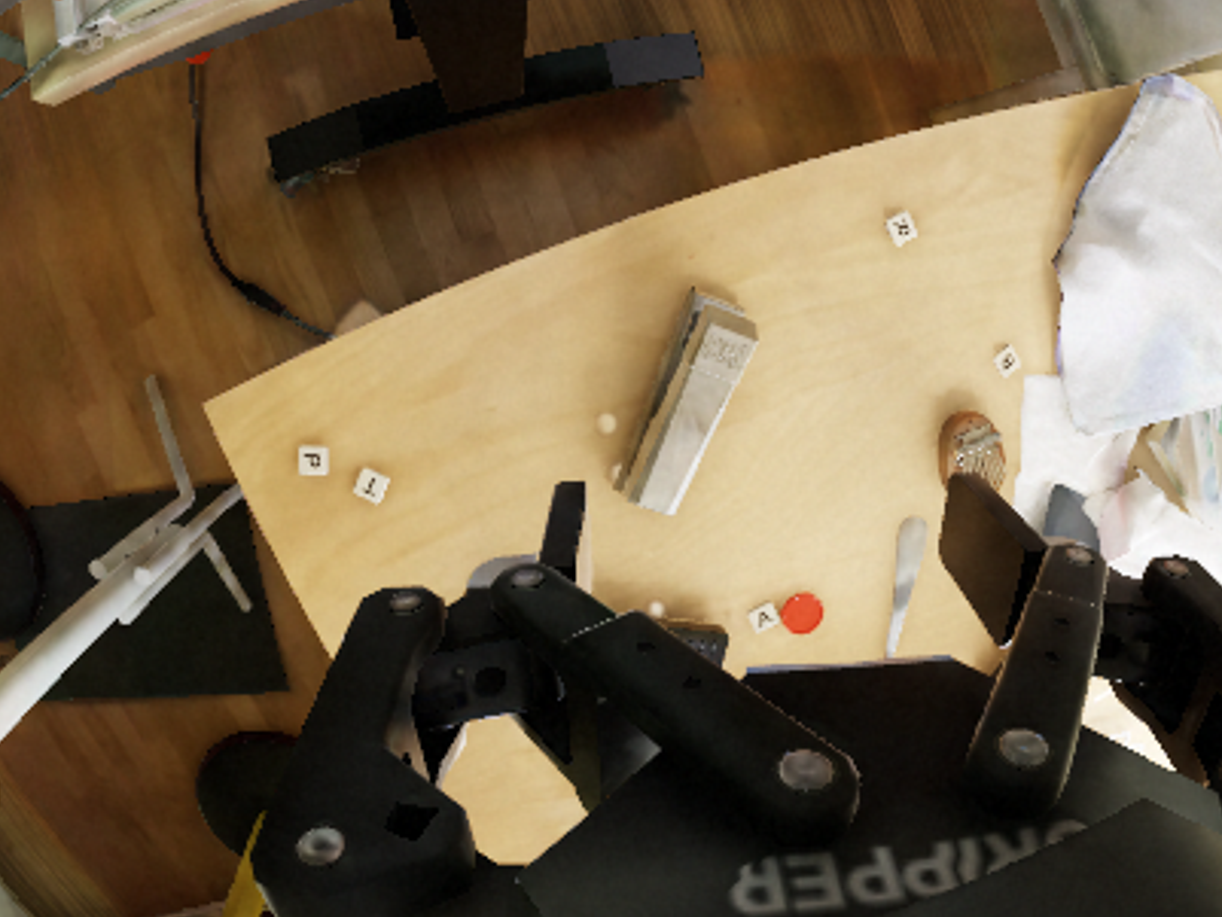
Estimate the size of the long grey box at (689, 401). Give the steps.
True span: about 13.7 cm
Edge pixels: (646, 508), (729, 302)
Span in pixels = sqrt((729 - 646)^2 + (508 - 302)^2) = 222 px
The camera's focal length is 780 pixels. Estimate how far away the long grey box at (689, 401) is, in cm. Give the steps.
Depth = focal length * true span / span in pixels = 780 * 13.7 / 222 = 48.1 cm
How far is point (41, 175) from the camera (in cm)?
96.3
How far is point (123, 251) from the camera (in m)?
1.033
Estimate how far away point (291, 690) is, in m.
1.294
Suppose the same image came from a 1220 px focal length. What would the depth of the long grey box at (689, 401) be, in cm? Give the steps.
Depth = focal length * true span / span in pixels = 1220 * 13.7 / 222 = 75.3 cm
